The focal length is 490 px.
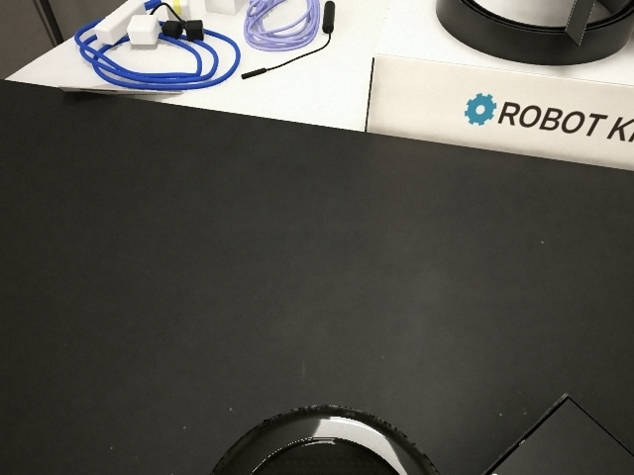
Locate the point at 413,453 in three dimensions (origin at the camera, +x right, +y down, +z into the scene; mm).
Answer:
(24, 53, 119)

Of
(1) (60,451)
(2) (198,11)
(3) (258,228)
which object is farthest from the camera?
(2) (198,11)

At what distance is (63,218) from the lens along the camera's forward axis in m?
0.478

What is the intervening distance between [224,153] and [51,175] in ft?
0.599

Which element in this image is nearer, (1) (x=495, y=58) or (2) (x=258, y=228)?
(2) (x=258, y=228)

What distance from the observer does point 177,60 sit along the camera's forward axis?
27.54 inches

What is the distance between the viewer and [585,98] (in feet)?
1.614

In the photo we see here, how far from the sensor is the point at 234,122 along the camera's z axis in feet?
1.884

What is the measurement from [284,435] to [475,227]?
0.390 m

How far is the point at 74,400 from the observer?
1.192 feet

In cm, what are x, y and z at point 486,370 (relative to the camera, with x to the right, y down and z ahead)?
(13.2, 10.4, 37.8)

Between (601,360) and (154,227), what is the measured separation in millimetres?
406

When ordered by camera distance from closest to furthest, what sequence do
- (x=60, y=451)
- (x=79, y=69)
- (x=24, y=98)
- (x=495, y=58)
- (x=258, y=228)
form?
(x=60, y=451)
(x=258, y=228)
(x=495, y=58)
(x=24, y=98)
(x=79, y=69)

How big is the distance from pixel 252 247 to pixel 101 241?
14.3 cm

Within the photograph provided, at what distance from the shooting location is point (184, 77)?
656 millimetres

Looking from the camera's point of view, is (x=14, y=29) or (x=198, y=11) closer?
(x=198, y=11)

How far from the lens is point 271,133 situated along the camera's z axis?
562 mm

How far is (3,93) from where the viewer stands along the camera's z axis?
0.611 metres

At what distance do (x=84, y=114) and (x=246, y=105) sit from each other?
194mm

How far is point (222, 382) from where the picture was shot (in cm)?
37.2

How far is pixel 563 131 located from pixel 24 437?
56.8cm

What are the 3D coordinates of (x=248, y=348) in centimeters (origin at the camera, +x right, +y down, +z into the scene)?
(-5.5, 8.9, 39.0)

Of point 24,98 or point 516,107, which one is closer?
point 516,107
